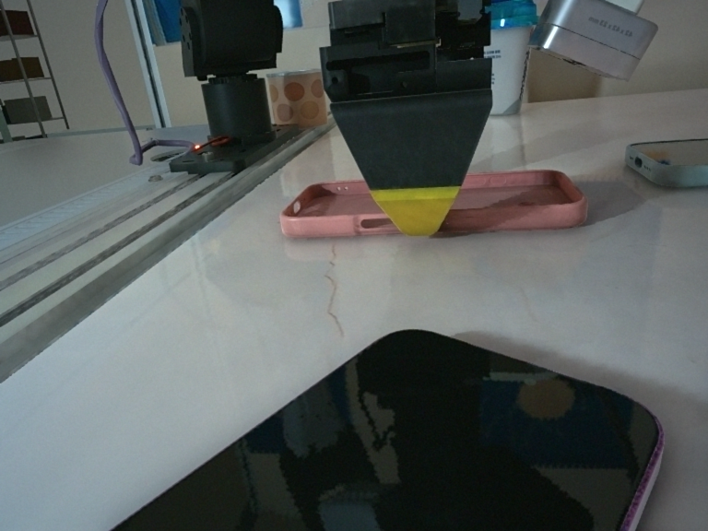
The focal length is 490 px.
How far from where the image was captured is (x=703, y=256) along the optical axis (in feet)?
0.615

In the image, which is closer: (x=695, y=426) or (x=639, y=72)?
(x=695, y=426)

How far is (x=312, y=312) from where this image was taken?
177mm

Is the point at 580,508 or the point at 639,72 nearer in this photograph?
the point at 580,508

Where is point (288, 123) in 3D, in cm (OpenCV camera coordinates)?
(-8.2, -17.8, 61.7)

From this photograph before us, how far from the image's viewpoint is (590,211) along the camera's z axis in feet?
0.811

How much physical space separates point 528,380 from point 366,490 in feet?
0.159

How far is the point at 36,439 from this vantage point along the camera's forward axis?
128mm

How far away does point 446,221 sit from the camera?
9.17 inches

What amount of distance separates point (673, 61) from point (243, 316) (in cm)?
77.6

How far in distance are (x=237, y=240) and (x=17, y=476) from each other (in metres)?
0.159

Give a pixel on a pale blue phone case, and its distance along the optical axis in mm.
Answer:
(660, 174), 272 mm

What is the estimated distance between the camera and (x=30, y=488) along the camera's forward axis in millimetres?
112

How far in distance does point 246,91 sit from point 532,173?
0.294m

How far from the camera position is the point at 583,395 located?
0.109 meters

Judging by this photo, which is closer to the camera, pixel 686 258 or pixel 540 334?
pixel 540 334

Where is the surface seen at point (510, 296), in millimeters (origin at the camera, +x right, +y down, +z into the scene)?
(55, 11, 174)

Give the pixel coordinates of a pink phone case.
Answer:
(519, 190)

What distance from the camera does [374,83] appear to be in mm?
193
